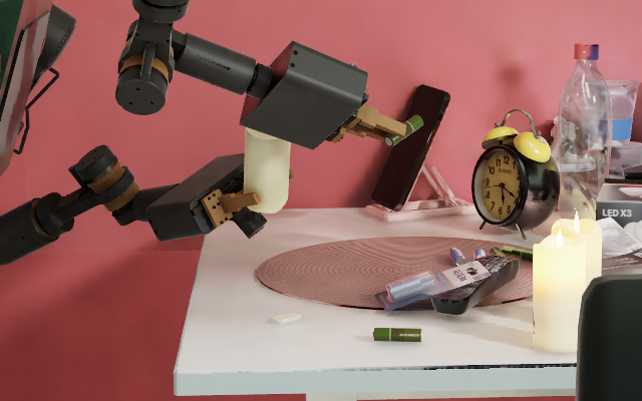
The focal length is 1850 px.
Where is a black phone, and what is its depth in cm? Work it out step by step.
Position in the image: (392, 189)
Edge pixels: (385, 207), (436, 88)
Apparent size = sqrt((436 - 385)**2 + (207 - 88)**2) = 129 px
Actual size ~ 17.8 cm
Depth = focal length * actual size / apparent size = 1850 * 17.8 / 129 = 255.3 cm
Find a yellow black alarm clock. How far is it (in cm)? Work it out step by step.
Position in the image: (531, 197)
Edge pixels: (504, 229), (532, 122)
Apparent size = sqrt((532 - 504)**2 + (229 - 122)**2) = 111 px
Actual size ~ 14.3 cm
Depth = focal length * actual size / apparent size = 1850 * 14.3 / 111 = 238.3 cm
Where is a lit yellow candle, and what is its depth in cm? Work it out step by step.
Position in the image: (551, 324)
Edge pixels: (559, 229), (559, 352)
Apparent size = 352 - 229 = 123 px
Actual size ~ 12.3 cm
Depth = focal length * actual size / apparent size = 1850 * 12.3 / 123 = 185.0 cm
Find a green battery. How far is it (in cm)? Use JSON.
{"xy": [415, 124], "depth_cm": 200.7}
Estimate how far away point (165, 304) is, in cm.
264.3
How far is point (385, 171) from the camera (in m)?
2.573
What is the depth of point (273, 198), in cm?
213.5
